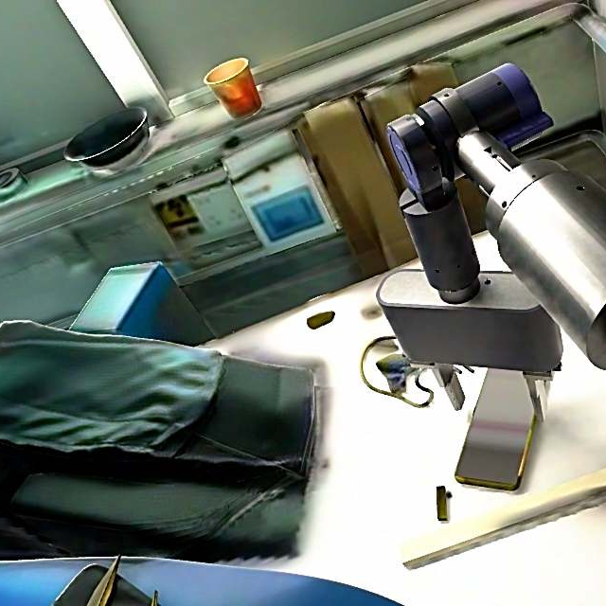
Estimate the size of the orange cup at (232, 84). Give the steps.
True size ≈ 9.3 cm
Edges: (222, 64), (248, 116)
Size in pixels = √((248 - 222)² + (116 - 64)²) = 58 px
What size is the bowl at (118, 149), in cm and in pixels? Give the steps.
True size ≈ 12.6 cm
Edges: (74, 162), (148, 125)
Size in pixels = √((148 - 74)² + (162 - 125)²) = 83 px
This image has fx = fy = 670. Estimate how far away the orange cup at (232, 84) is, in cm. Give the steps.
Distance from the camera = focal length × true size / size in pixels = 670 × 9.3 / 58 = 107.4 cm
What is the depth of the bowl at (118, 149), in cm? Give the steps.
Distance from the camera = focal length × true size / size in pixels = 670 × 12.6 / 83 = 101.7 cm
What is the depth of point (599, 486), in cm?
62.0
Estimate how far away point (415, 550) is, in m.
0.64
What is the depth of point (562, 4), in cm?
102.1
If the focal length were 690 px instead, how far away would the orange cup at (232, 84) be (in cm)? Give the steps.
Distance from the camera = focal length × true size / size in pixels = 690 × 9.3 / 58 = 110.6 cm
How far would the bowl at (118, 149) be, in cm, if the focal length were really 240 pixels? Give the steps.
Distance from the camera = focal length × true size / size in pixels = 240 × 12.6 / 83 = 36.4 cm
